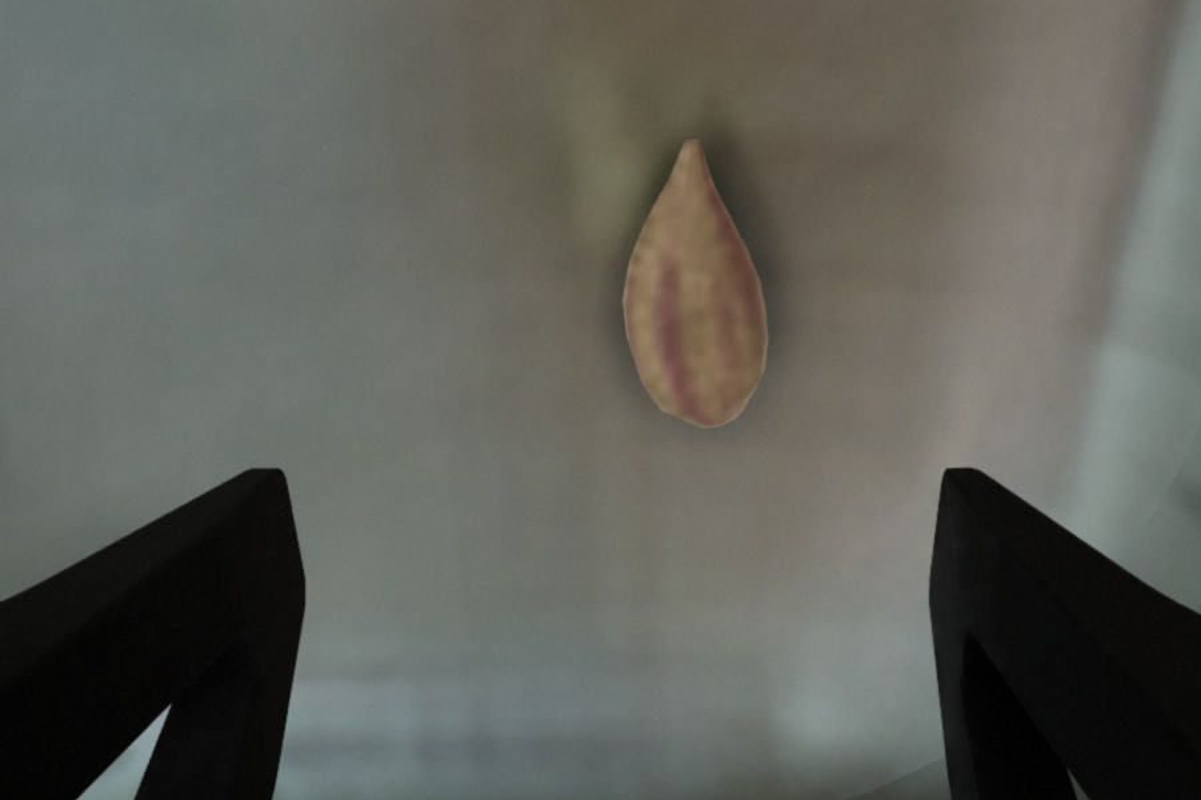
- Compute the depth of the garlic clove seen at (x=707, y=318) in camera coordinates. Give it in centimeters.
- 16.0 cm
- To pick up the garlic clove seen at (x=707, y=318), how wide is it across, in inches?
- 0.6 in
